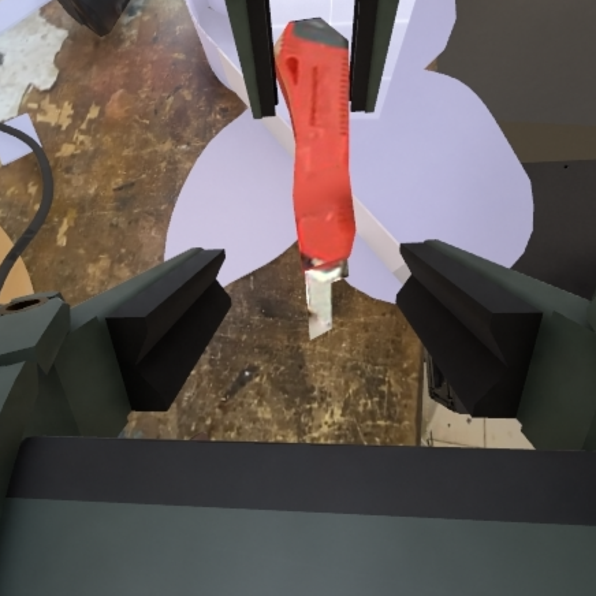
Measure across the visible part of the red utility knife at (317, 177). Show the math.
Actual size: about 17.6 cm
Opposite edges: (309, 19), (326, 332)
Apparent size = sqrt((326 - 309)^2 + (332 - 19)^2) = 313 px
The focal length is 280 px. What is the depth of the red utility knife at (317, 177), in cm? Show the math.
Depth = focal length * actual size / apparent size = 280 * 17.6 / 313 = 15.7 cm
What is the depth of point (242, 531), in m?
0.018
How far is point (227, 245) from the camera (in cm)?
28.3
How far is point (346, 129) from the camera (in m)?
0.149
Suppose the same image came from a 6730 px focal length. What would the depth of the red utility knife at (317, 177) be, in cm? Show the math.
Depth = focal length * actual size / apparent size = 6730 * 17.6 / 313 = 378.4 cm
